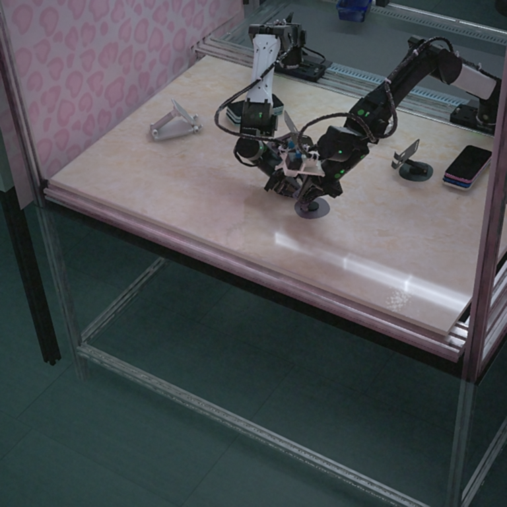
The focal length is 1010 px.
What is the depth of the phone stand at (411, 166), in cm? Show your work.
True size ≈ 8.9 cm
Edge pixels: (404, 150), (418, 181)
Size in pixels = √((418 − 404)² + (181 − 150)²) = 34 px
Depth = focal length × true size ÷ size in pixels = 1010 × 8.9 ÷ 34 = 264.4 cm
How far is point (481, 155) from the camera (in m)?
2.526
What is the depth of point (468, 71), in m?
2.439
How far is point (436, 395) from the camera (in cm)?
297.1
